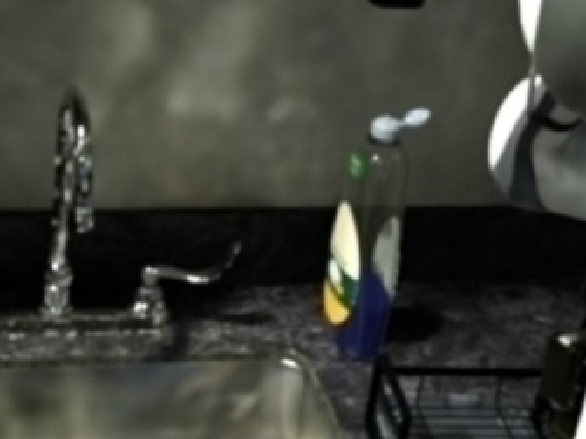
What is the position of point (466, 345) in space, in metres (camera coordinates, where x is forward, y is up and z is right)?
(1.531, -0.142, 0.195)

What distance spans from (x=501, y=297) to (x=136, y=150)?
482 millimetres

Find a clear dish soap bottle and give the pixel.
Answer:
[356,230]

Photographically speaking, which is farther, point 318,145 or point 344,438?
point 318,145

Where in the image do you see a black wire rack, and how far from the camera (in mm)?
(473, 429), 1382 mm

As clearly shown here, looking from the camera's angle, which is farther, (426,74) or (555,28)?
(426,74)

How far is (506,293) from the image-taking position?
1651 millimetres

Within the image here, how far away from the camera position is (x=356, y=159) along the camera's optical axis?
1.404m

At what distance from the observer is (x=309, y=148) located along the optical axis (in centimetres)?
154.4

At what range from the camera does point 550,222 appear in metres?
1.660

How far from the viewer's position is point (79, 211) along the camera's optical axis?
1244 mm

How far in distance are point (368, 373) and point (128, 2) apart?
1.544 feet

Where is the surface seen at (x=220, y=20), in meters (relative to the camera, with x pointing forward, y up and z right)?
(1.440, 0.214, -0.077)

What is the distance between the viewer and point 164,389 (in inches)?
57.39

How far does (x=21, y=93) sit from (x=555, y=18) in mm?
955

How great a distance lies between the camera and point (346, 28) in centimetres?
148.5

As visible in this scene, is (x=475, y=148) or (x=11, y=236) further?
(x=475, y=148)

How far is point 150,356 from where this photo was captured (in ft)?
4.701

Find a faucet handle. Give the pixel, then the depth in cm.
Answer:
(156, 272), 145.3 cm

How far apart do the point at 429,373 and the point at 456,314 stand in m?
0.250
